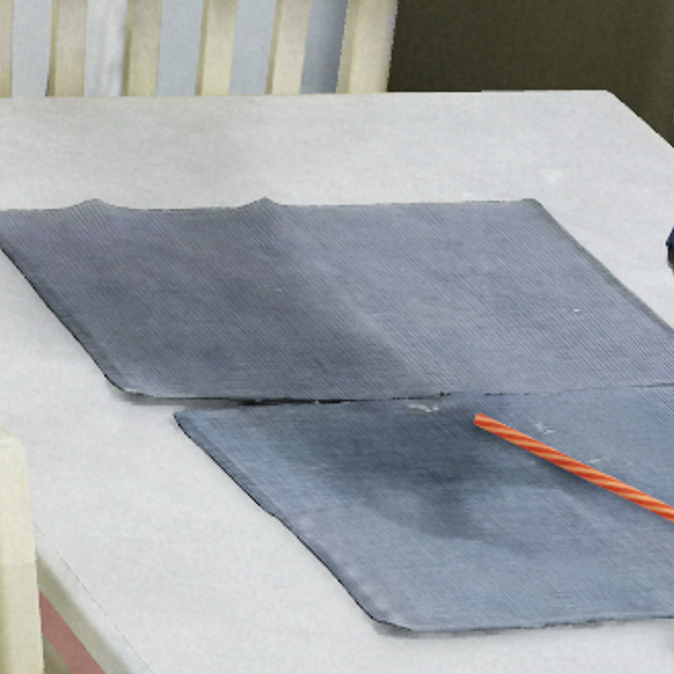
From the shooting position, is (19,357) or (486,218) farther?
(486,218)

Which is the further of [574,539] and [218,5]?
[218,5]

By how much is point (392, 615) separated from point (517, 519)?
0.624ft

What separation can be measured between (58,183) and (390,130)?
12.48 inches

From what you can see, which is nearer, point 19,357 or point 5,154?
point 19,357

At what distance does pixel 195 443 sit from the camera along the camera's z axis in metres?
3.86

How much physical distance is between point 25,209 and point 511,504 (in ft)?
1.72

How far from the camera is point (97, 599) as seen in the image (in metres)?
3.62

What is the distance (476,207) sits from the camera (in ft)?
14.19

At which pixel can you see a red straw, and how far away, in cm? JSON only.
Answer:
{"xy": [509, 431], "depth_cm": 393.1}

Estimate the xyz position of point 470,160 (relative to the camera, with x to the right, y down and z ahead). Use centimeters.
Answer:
(10.0, -13.2, 442.0)

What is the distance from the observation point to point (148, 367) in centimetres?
396.1

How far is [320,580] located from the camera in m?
3.69

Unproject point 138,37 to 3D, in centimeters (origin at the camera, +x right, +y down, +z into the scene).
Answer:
(-15.4, -23.1, 456.0)

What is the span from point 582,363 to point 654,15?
4.943 ft

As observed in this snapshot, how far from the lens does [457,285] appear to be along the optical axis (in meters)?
4.18

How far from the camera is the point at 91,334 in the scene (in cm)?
399.8

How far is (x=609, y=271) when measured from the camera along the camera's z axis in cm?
424.5

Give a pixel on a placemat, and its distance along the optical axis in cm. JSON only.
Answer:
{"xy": [345, 318], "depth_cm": 409.1}
